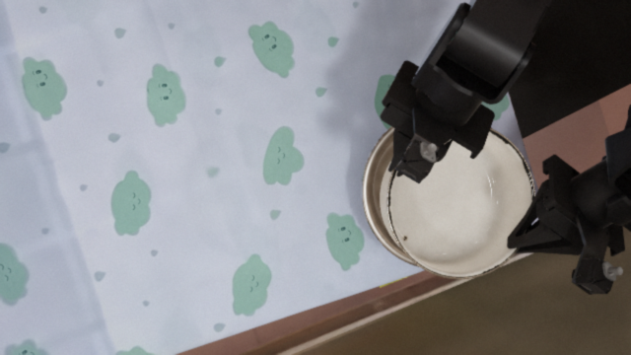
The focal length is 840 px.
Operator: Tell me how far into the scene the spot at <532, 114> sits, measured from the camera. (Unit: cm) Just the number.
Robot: 162.2
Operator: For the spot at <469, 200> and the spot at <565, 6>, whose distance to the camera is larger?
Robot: spot at <565, 6>
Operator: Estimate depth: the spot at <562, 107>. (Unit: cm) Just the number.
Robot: 163.2
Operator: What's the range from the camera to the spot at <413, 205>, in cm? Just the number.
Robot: 93.0
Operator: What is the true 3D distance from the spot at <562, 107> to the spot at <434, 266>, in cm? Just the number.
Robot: 85.1
